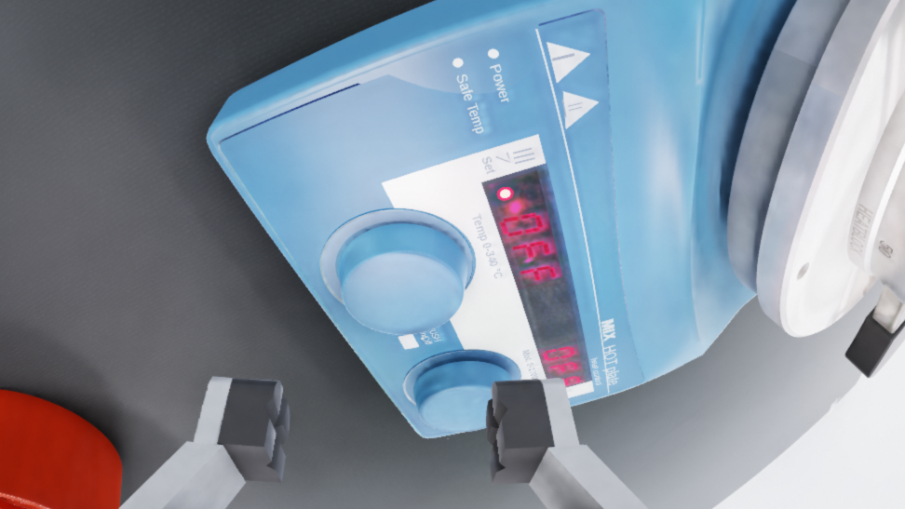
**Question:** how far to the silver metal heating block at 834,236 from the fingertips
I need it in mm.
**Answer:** 134 mm

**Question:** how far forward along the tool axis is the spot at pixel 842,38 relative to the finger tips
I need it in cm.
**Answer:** 3.6 cm

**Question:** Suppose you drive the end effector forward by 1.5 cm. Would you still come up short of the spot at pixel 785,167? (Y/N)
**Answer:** Y

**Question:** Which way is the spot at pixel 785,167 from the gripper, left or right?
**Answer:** Right

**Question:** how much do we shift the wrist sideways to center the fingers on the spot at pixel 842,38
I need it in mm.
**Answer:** Right: 110 mm

